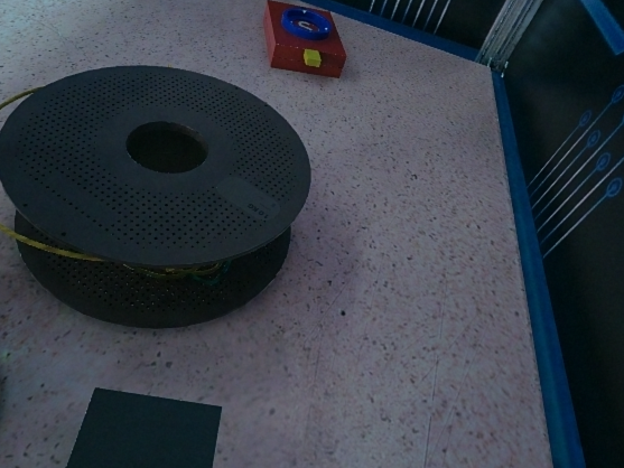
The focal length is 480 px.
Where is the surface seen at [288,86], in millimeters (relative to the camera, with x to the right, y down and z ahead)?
(-27, -167, 540)

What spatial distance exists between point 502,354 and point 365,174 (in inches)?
7.97

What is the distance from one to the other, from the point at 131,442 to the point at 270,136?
0.819 feet

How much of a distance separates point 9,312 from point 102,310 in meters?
0.053

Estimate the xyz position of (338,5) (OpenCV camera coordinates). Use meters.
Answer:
(0.043, -0.371, 0.771)

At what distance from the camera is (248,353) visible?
311 millimetres

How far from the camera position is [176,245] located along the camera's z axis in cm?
26.7

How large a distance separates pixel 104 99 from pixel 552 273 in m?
0.408

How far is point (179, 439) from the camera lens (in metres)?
0.156

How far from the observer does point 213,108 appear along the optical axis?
361mm

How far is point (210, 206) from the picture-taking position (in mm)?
296

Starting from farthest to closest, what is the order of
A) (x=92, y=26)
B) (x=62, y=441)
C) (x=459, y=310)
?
(x=92, y=26) → (x=459, y=310) → (x=62, y=441)

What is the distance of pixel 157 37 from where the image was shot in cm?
53.7

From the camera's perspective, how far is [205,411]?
16.4 centimetres

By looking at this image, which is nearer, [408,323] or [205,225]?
[205,225]

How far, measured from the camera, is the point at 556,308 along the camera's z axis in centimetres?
42.6

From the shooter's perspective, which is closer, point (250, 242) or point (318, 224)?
point (250, 242)
